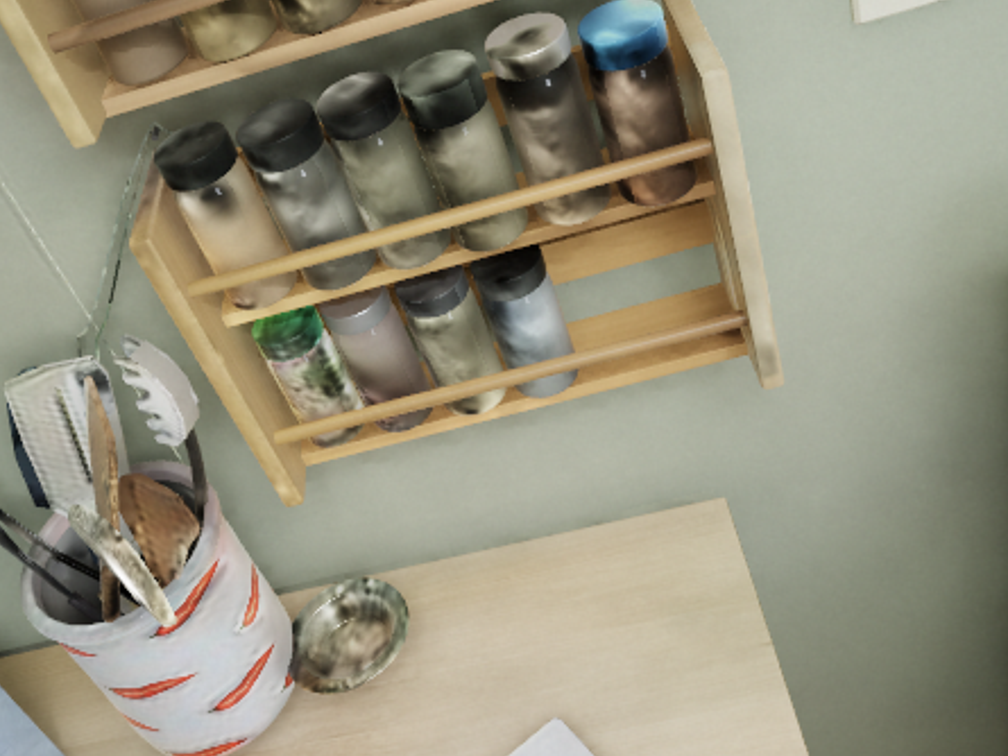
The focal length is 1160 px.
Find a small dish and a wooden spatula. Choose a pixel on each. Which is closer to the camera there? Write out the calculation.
Small dish: at (329, 630), depth ~ 88.8 cm
Wooden spatula: at (109, 490), depth ~ 69.6 cm
Comparison: 69.6 < 88.8
Answer: wooden spatula
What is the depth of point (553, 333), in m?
0.708
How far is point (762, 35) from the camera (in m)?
0.664
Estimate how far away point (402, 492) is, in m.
0.883
